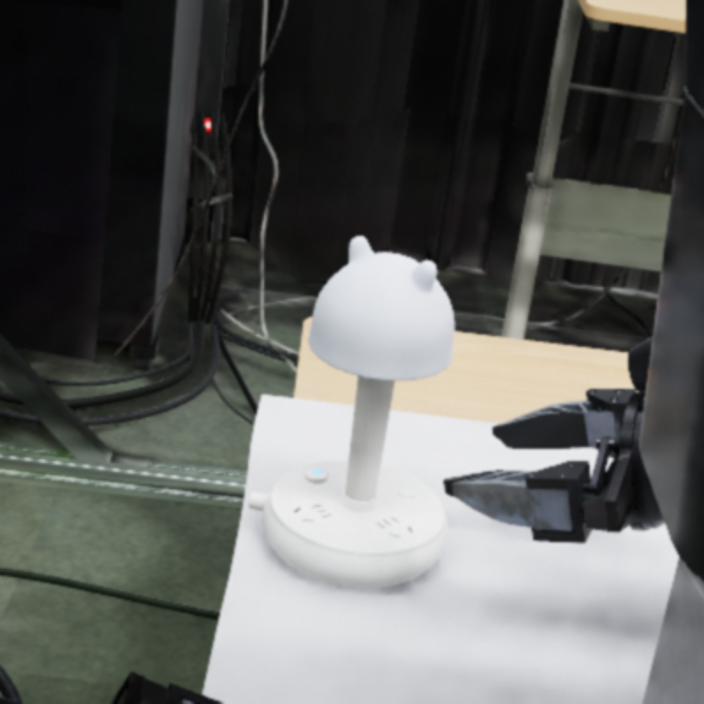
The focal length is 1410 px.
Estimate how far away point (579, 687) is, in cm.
81.5
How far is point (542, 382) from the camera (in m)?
1.245
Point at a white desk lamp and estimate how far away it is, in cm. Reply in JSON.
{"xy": [351, 525], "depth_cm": 88.3}
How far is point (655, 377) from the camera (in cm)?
45.1
